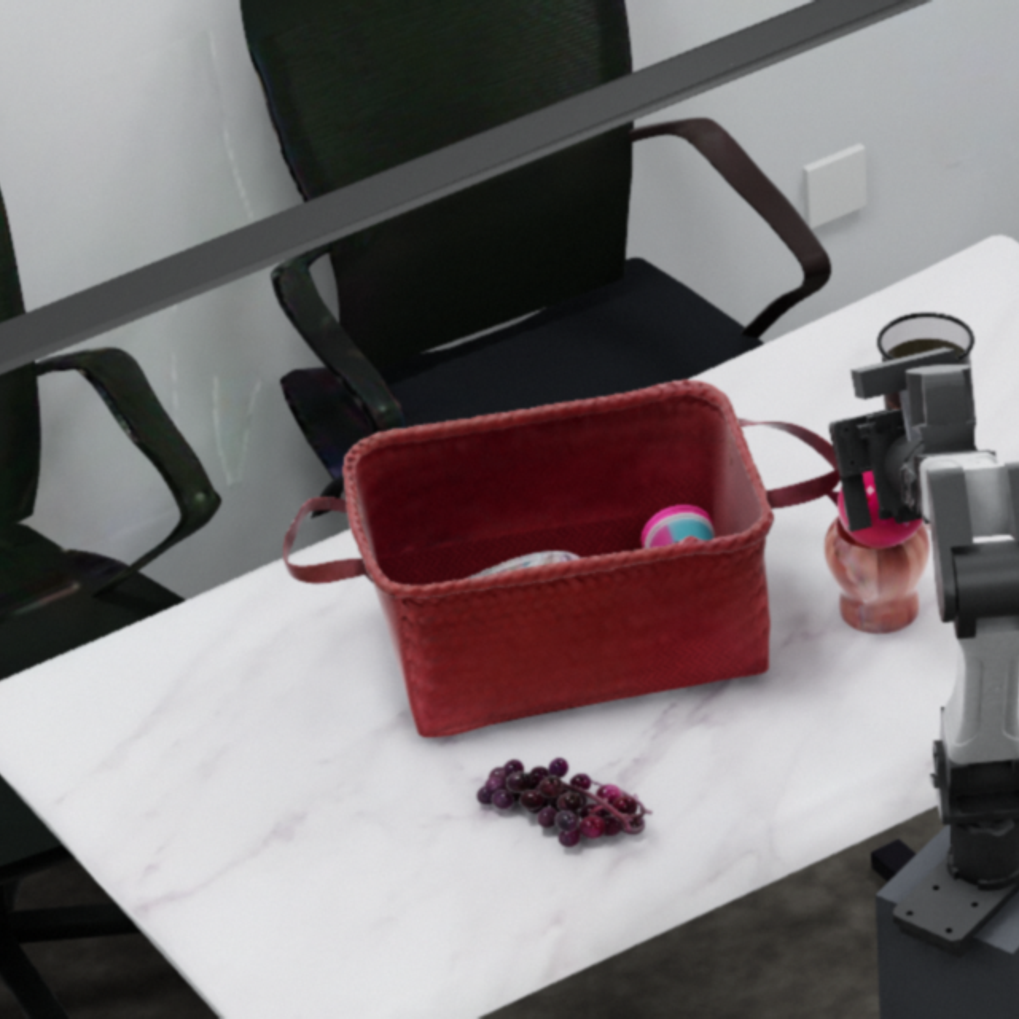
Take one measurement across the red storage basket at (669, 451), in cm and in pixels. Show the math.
Physical span: about 29.4 cm
Opposite edges: (539, 406), (598, 703)
Span in pixels = sqrt((598 - 539)^2 + (703 - 406)^2) = 303 px
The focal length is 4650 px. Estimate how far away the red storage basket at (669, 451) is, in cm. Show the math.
Depth = focal length * physical span / span in pixels = 4650 * 29.4 / 303 = 451.2 cm
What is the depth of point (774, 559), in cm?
442.2
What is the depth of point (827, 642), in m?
4.31
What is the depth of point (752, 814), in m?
4.12
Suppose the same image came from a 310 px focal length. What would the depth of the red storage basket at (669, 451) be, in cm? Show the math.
Depth = focal length * physical span / span in pixels = 310 * 29.4 / 303 = 30.1 cm
